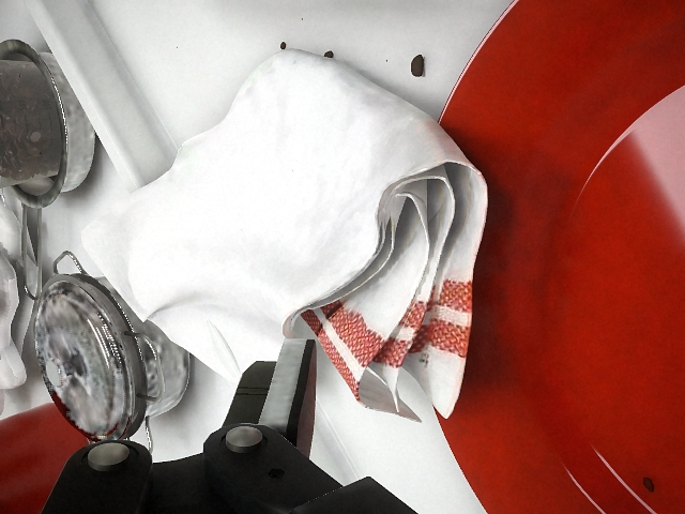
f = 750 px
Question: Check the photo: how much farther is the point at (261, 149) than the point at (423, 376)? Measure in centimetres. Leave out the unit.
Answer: 6.3

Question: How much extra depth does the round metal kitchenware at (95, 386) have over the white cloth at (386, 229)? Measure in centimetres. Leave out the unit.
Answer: 14.9

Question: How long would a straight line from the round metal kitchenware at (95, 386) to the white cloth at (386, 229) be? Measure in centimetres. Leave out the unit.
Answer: 22.5

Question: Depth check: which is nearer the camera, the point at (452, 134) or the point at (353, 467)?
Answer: point at (452, 134)

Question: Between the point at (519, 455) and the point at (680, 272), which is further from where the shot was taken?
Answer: point at (519, 455)

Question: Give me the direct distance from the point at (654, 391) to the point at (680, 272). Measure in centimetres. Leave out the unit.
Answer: 4.2

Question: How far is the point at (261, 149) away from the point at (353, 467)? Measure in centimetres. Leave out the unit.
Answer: 15.6

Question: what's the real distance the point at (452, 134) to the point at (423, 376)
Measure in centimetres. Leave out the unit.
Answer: 8.5

